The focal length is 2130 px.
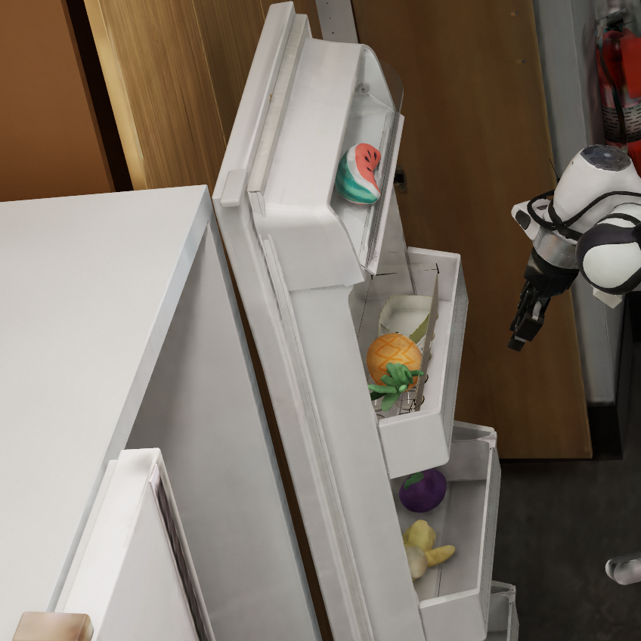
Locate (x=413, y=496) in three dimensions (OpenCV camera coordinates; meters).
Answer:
(0.145, 0.273, 3.311)

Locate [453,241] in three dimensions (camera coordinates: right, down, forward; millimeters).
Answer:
(272, -161, 4353)

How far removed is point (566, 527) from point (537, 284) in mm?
1634

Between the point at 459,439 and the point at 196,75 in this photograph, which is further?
the point at 459,439

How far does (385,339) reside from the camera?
3.00 m

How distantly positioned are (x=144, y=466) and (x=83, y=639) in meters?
0.28

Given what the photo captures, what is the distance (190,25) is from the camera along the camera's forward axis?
9.722ft

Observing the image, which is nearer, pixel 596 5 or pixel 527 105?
pixel 527 105

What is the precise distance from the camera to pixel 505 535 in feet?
15.12

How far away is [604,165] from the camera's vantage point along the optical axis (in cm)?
292.2

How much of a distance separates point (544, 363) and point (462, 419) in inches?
9.66

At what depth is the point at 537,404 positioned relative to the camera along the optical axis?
4.55 metres

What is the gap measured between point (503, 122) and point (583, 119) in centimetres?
21.4

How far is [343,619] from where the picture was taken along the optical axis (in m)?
3.01

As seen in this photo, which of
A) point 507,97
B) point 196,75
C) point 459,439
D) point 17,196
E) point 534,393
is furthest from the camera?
point 534,393

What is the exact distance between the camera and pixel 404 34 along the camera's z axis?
13.437 feet

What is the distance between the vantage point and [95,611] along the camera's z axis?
6.615ft
